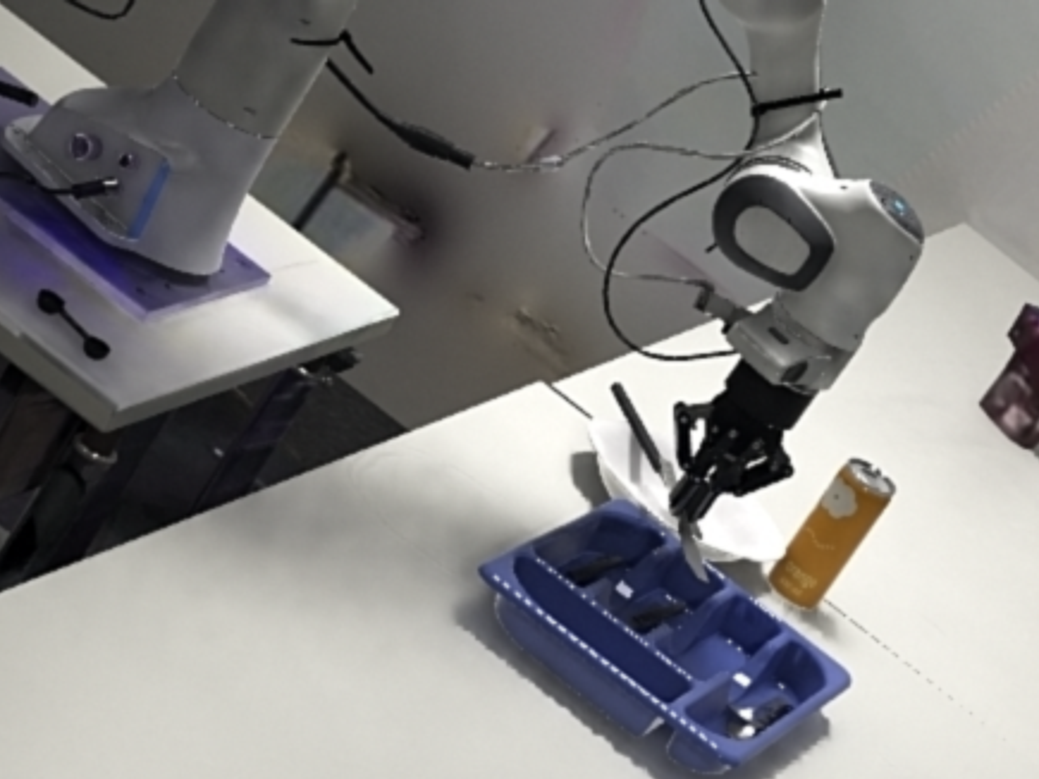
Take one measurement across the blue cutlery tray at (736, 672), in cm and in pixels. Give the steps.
Real span ≈ 28.2 cm
Edges: (531, 540), (782, 735)
Span in pixels = √((782 − 531)² + (735 − 540)²) = 318 px
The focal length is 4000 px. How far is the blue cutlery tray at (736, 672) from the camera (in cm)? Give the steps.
Depth = focal length × real span ÷ span in pixels = 4000 × 28.2 ÷ 318 = 354.7 cm
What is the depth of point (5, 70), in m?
3.75
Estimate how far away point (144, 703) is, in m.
2.98
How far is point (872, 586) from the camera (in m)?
4.04
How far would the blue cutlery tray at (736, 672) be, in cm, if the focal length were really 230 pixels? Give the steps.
Depth = focal length × real span ÷ span in pixels = 230 × 28.2 ÷ 318 = 20.4 cm
